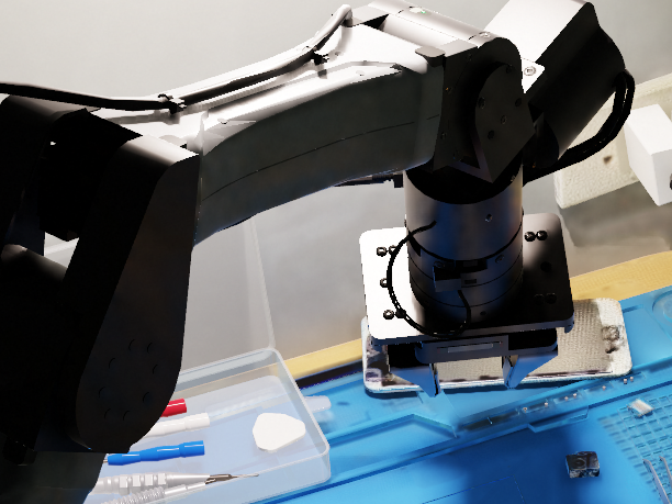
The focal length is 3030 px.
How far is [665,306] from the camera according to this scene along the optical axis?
5.794 feet

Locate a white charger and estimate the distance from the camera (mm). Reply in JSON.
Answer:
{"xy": [648, 145], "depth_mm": 1719}

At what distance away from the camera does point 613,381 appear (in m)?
1.715

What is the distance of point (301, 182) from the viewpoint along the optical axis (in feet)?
4.251

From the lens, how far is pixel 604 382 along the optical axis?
5.629 ft

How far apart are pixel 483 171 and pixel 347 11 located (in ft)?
0.344

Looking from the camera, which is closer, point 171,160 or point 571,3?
point 171,160

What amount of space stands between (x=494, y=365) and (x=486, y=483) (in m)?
0.095

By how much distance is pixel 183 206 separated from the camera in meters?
1.201

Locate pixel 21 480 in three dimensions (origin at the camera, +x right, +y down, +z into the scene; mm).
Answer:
(-126, 91, 1208)

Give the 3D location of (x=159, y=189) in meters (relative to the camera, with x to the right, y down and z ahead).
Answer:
(-0.069, -0.025, 1.185)

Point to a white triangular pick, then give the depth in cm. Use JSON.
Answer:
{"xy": [284, 427], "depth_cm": 169.2}

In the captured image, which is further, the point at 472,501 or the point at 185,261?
the point at 472,501

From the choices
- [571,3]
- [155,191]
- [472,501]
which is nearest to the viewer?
[155,191]

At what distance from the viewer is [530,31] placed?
1.440 m

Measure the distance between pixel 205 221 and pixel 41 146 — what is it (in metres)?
0.076

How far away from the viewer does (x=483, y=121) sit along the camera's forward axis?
4.484 feet

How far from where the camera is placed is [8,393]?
1.217 metres

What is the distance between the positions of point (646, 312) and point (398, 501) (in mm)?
213
